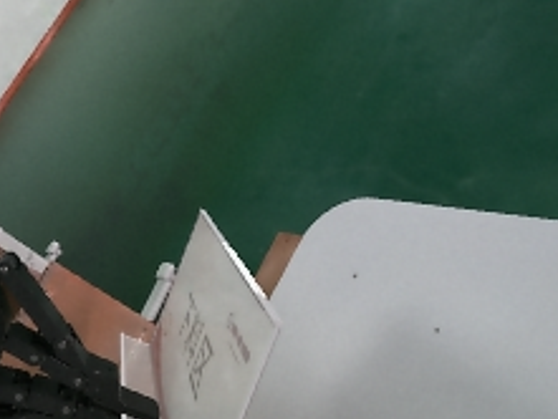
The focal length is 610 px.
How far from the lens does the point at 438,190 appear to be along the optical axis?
5.232 feet

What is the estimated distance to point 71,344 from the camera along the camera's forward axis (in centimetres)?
32.3

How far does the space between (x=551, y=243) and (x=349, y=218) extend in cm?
17.1

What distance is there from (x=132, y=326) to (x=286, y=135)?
5.166ft

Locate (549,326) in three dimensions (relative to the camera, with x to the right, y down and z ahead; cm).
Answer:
(15.7, 6.9, 47.3)

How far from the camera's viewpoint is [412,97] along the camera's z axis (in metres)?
1.821

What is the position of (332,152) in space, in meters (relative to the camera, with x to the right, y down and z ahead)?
(0.129, -0.172, 1.896)

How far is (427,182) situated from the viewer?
162.5 centimetres

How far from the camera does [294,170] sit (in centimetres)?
195.7

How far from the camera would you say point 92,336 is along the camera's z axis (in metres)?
0.527

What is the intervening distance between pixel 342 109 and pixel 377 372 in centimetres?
152.0

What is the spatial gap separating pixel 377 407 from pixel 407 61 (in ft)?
5.073

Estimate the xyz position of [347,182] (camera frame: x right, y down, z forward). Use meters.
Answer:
(0.158, -0.080, 1.788)

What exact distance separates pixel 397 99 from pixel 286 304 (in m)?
1.334

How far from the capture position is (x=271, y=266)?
1520mm

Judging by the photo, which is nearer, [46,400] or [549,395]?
[46,400]

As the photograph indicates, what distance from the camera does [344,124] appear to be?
1.931m

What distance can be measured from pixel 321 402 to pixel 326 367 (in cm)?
2.9

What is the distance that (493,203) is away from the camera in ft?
4.892
